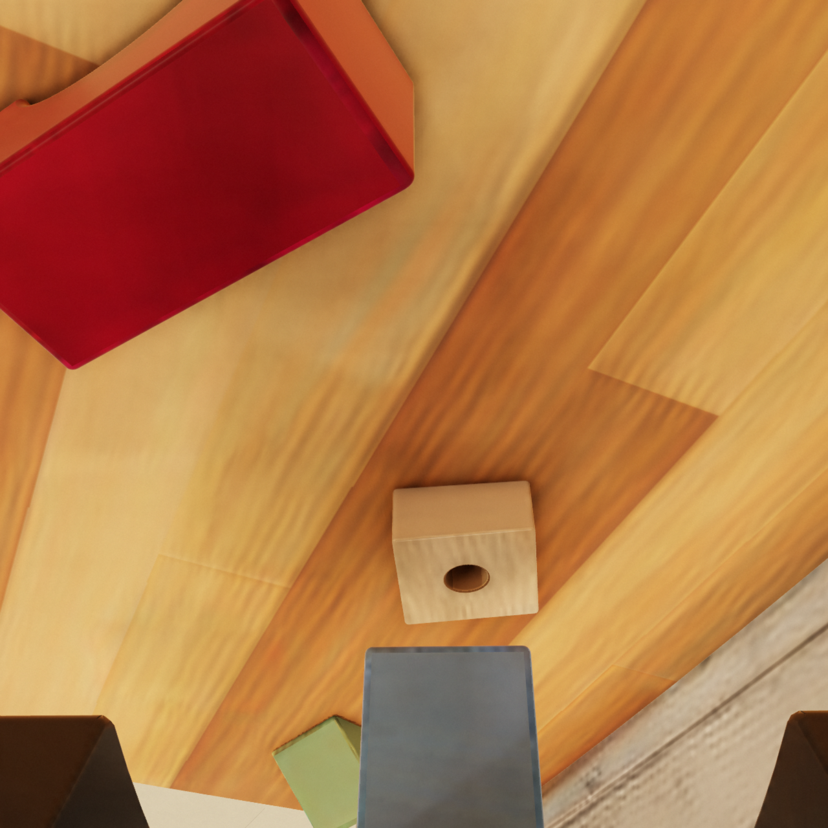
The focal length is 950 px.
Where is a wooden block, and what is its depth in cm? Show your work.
Pixel: (491, 547)
Opposite edges: (394, 557), (535, 547)
Span in pixels = √((535 - 394)² + (557 - 547)²) = 141 px
Real span ≈ 2.9 cm
Depth = focal length × real span / span in pixels = 950 × 2.9 / 141 = 19.5 cm
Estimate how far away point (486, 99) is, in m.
0.142
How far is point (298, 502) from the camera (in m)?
0.204
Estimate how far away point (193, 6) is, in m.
0.116
